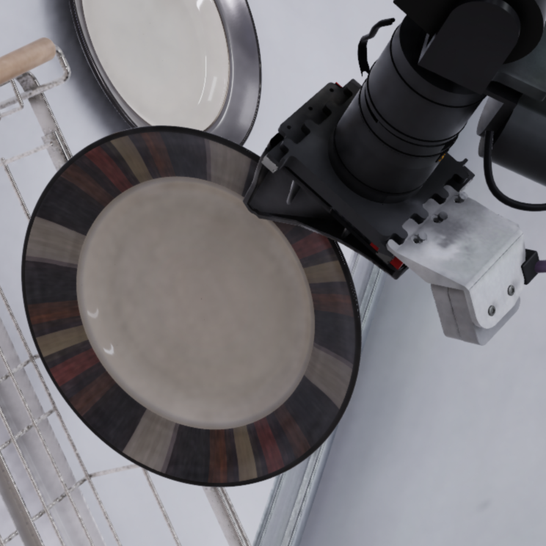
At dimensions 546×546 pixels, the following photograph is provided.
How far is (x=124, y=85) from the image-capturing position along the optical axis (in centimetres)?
176.9

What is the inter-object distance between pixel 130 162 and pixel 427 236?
8.35 inches

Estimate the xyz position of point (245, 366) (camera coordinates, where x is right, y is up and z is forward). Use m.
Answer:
(-0.017, -0.056, 1.417)

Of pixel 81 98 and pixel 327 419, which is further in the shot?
pixel 81 98

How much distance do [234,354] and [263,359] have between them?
2.0cm

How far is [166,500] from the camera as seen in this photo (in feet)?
5.56

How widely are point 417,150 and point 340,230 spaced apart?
0.10 meters

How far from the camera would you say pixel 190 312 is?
1.42 m

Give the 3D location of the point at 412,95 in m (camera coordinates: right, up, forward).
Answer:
(0.071, 0.090, 1.193)

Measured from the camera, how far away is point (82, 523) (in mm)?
1501

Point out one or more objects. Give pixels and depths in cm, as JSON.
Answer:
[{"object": "wire dish rack", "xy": [55, 141], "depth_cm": 144.9}, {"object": "plate", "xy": [233, 369], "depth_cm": 142.2}]

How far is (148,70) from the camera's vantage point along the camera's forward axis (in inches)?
70.88

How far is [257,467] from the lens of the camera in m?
1.41

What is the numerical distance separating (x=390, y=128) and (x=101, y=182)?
0.813 ft

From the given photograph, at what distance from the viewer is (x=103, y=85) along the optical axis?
67.16 inches

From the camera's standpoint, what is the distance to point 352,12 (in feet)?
6.83

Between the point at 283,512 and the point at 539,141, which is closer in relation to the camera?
the point at 539,141
